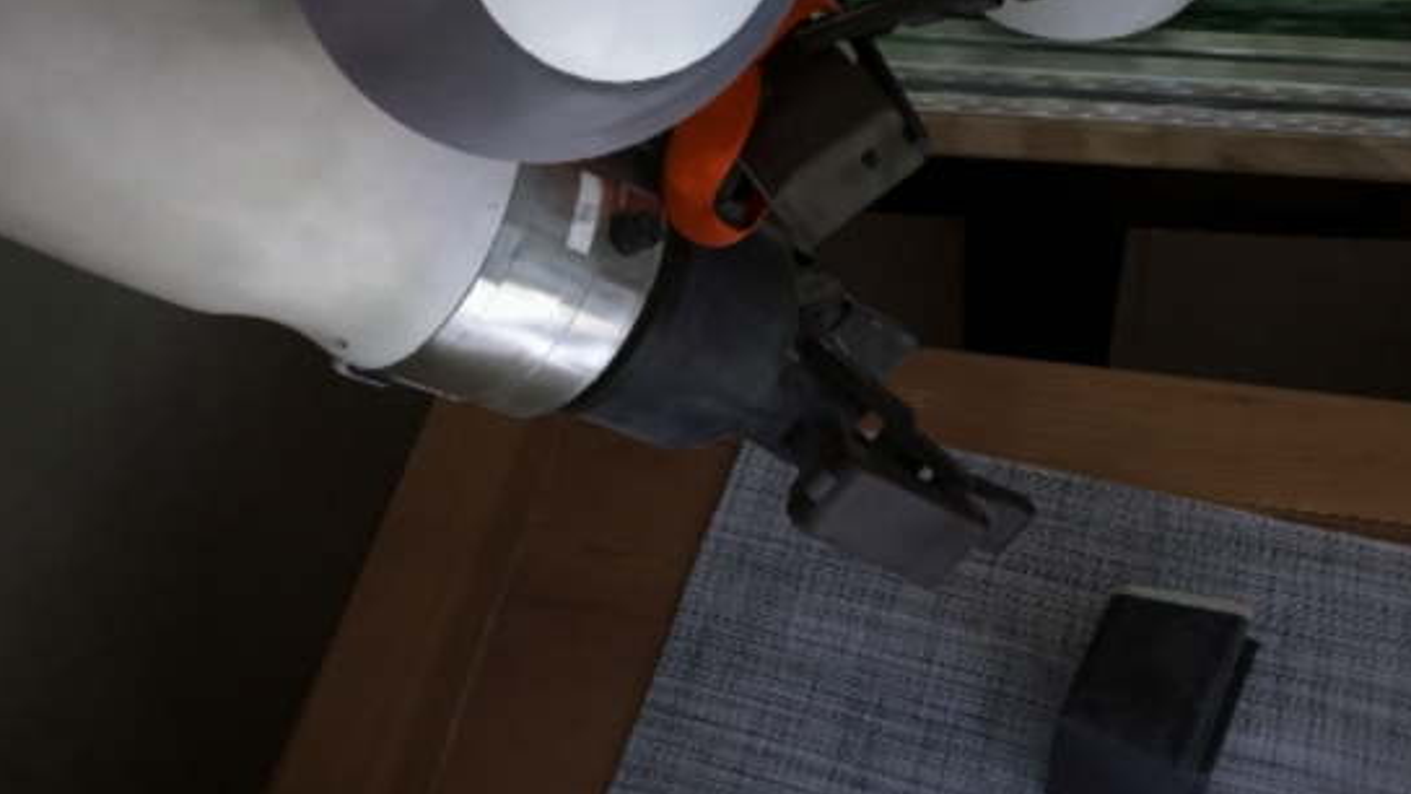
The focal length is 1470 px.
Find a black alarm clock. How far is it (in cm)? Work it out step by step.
Pixel: (1181, 665)
Edges: (1074, 679), (1226, 736)
Span in the image = sqrt((1226 - 1074)**2 + (736 - 679)**2) = 162 px
Real span ~ 6.6 cm
Distance from the camera = focal length * real span / span in the image = 1470 * 6.6 / 162 = 59.9 cm
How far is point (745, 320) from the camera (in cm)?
40.3
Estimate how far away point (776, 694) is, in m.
0.727
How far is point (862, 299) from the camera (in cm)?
166.7
